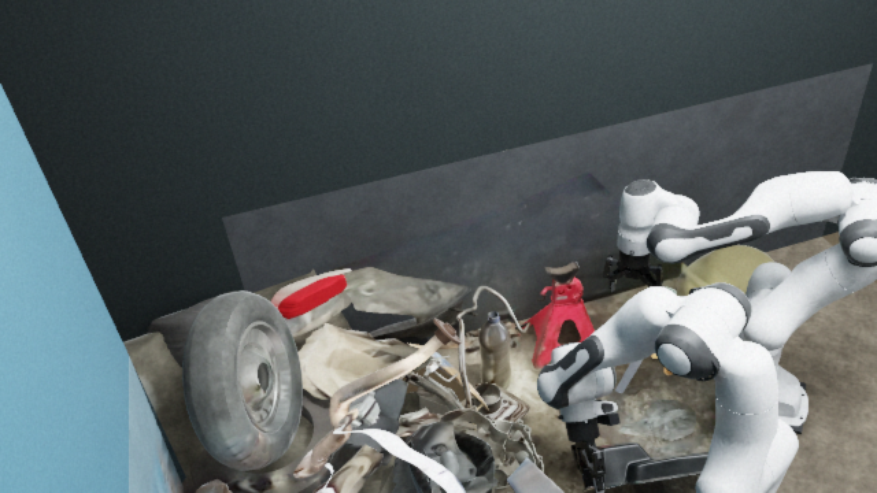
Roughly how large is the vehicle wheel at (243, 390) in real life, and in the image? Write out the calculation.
Real size: about 37.6 cm
Endpoints: (231, 293), (253, 469)
Size in the image = sqrt((253 - 231)^2 + (469 - 293)^2) = 177 px
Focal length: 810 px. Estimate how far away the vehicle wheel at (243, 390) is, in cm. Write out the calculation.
Distance from the camera = focal length * real size / size in the image = 810 * 37.6 / 177 = 172.1 cm
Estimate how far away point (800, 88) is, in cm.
220.5
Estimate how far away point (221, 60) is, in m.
1.67
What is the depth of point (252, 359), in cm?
176.2
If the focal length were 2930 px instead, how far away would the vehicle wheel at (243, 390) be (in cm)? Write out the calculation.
Distance from the camera = focal length * real size / size in the image = 2930 * 37.6 / 177 = 622.4 cm
